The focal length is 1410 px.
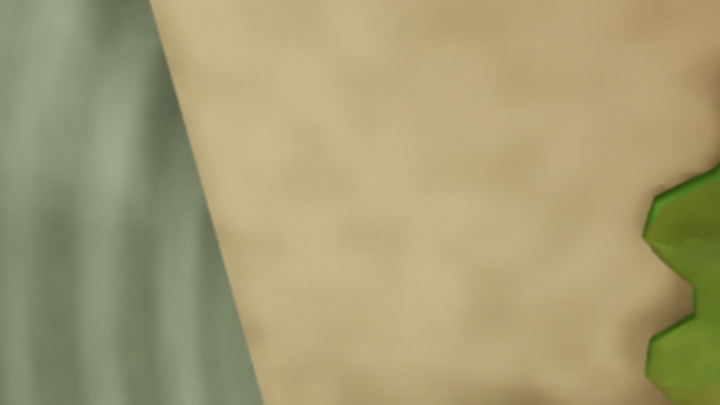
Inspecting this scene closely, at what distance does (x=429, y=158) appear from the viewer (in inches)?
3.53

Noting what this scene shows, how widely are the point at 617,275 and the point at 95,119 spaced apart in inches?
1.65

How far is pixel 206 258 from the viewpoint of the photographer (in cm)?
11.7

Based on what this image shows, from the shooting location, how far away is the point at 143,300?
0.388ft

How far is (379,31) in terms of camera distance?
85 mm

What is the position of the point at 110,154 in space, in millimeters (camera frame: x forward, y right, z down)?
(110, -19, -4)

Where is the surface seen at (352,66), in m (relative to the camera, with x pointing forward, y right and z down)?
(0.087, 0.000, -0.008)

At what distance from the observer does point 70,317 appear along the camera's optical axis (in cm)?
11.7

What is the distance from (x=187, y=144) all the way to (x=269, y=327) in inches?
0.78

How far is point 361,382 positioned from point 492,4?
0.102ft

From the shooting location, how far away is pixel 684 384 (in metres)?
0.093

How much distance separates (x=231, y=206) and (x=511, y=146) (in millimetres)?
19

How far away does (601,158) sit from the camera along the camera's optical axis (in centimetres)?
8.8

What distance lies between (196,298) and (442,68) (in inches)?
1.61

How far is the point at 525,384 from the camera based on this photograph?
9.9cm

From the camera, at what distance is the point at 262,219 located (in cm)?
9.4

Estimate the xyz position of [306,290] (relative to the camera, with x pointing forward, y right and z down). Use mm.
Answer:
(97, -4, 6)
